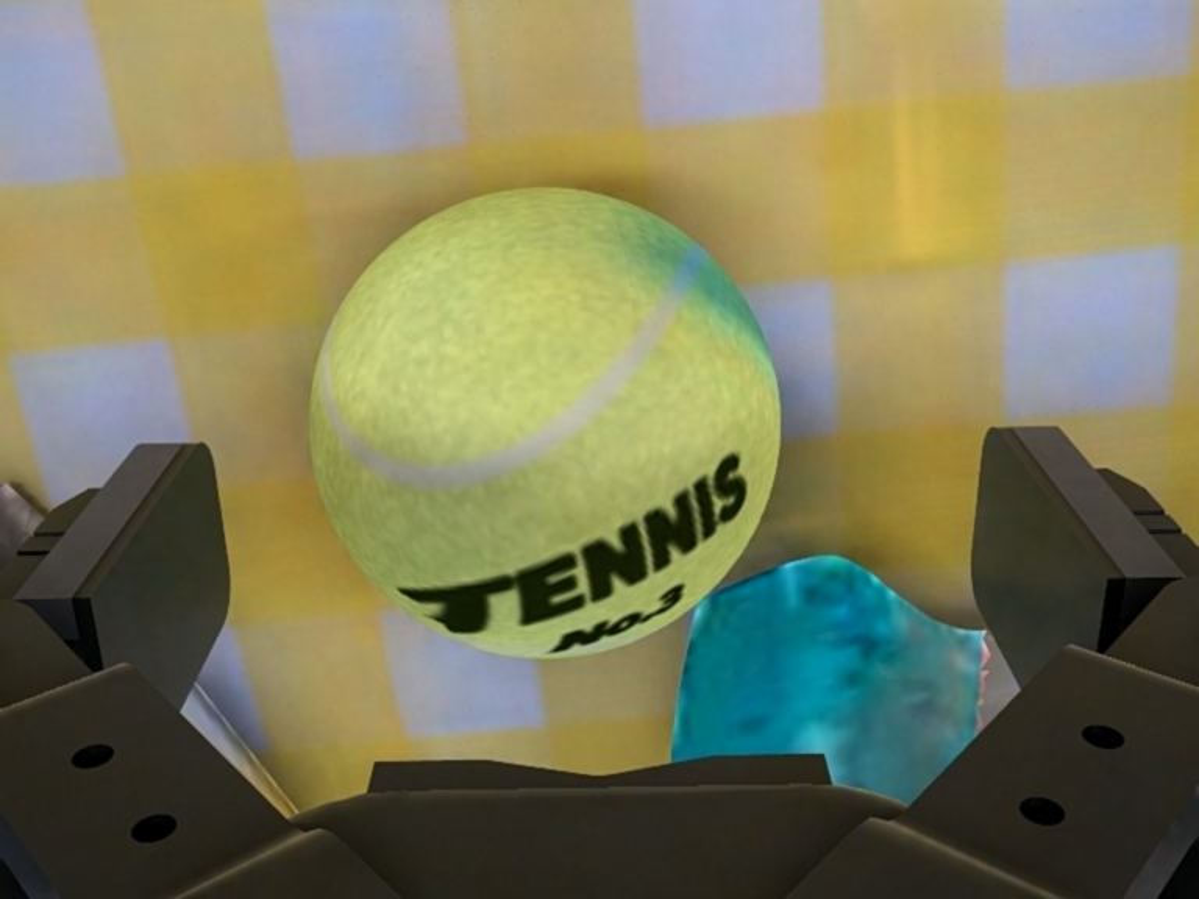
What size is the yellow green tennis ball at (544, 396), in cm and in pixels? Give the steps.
True size ≈ 6.1 cm
Edges: (544, 187), (544, 658)
Size in the image = 658 − 187 = 471 px
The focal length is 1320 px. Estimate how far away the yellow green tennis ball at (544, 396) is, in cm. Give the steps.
Distance = focal length × true size ÷ size in the image = 1320 × 6.1 ÷ 471 = 17.1 cm
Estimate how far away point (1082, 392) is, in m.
0.222
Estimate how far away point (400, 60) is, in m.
0.201
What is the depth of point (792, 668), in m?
0.215
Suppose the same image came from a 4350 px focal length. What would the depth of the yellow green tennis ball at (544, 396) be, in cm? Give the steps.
Distance = focal length × true size ÷ size in the image = 4350 × 6.1 ÷ 471 = 56.3 cm
